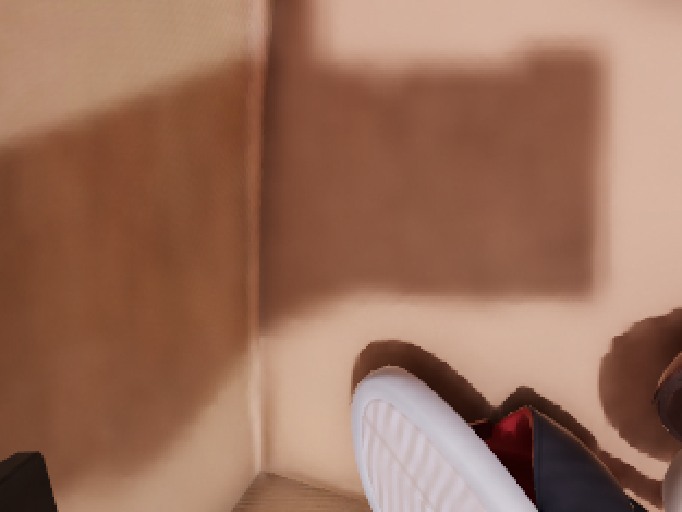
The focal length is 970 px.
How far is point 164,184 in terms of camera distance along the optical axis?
24.0cm

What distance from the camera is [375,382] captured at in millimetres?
283

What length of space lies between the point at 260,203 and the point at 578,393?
0.11m

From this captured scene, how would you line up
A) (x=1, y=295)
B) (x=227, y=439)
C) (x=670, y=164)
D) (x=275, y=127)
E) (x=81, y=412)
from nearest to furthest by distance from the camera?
(x=1, y=295) → (x=81, y=412) → (x=670, y=164) → (x=275, y=127) → (x=227, y=439)

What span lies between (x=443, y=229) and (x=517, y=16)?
0.216 ft

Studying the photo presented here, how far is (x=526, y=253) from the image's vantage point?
0.904 feet

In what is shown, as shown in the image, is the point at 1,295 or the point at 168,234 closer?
the point at 1,295

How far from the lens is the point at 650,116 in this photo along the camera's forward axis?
247 mm

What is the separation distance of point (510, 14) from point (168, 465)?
0.16 m

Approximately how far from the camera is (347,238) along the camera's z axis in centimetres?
29.5

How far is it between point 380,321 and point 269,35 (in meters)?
0.09

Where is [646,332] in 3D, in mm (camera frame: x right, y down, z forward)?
(87, 22, 271)

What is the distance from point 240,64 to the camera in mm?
264

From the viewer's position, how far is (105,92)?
0.20 metres

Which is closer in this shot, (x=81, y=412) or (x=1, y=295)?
(x=1, y=295)

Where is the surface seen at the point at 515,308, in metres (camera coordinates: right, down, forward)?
(0.051, 0.015, 0.284)

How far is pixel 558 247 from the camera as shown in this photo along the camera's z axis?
271mm

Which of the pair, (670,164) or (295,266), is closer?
(670,164)

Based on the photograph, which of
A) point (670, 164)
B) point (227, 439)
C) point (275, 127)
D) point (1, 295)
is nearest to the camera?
point (1, 295)

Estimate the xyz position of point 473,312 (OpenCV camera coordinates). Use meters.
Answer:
(0.040, 0.017, 0.289)

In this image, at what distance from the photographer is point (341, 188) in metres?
0.29

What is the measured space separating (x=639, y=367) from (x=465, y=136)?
3.30 inches

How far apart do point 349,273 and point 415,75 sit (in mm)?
67
